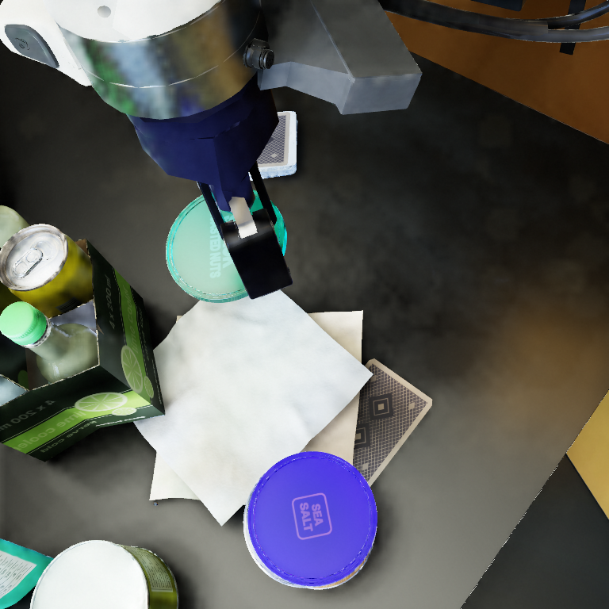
The playing card at 375,434 is at a depth of 533 millimetres.
Comparing the white napkin at 230,424 with the spot at 191,151, the nearer to the camera is the spot at 191,151.
The distance of the playing card at 375,434 from the spot at 32,556 is about 274 millimetres.
Going straight from the white napkin at 230,424 to the spot at 233,149 covers 274 millimetres.
Measured in 3D, the distance from the spot at 191,151 to the spot at 153,135 is 20 millimetres.
From the look of it, the spot at 233,149 is 340 millimetres from the camera.
Along the camera's viewing axis, the spot at 153,135 is 329 millimetres out.
The distance between the camera and the spot at 14,348 comes out to 477 millimetres.
